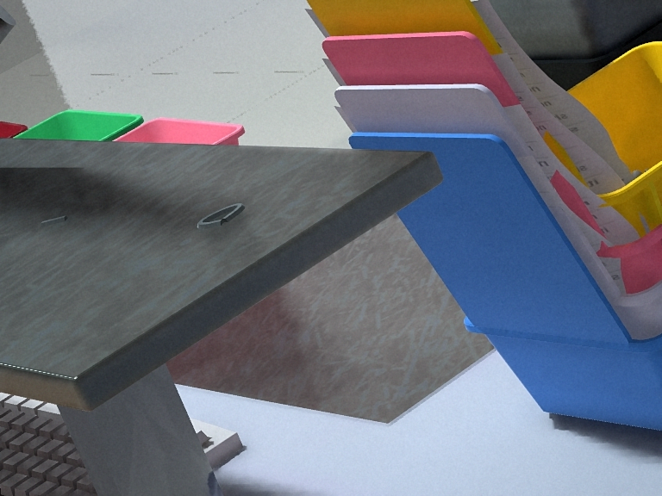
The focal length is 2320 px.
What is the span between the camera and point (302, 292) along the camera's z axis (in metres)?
1.625

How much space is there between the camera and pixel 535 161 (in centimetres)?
111.2

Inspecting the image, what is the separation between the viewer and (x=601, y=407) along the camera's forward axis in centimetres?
124.3

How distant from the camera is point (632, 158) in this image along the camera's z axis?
1.325 metres

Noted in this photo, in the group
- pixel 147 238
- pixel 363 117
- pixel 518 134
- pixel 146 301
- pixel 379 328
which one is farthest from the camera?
pixel 379 328

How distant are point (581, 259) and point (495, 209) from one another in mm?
51

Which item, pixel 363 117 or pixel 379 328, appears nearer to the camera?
pixel 363 117

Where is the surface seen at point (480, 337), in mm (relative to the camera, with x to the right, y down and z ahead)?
(92, 55, 1432)

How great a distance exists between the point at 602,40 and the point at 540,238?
0.738 m

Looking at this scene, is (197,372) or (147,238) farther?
(197,372)

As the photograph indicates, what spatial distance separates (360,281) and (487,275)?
0.392 m

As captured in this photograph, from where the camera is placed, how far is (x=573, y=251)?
1142 mm

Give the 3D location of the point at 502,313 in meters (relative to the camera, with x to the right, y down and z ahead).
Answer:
(0.091, 0.035, 1.235)

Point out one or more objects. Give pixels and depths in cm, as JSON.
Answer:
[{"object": "blue plastic bin", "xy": [551, 354], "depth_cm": 124.0}]

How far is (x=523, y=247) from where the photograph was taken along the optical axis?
45.99 inches

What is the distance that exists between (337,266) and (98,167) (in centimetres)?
48.9

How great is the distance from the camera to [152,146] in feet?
3.854

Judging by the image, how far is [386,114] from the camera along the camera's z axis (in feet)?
3.857
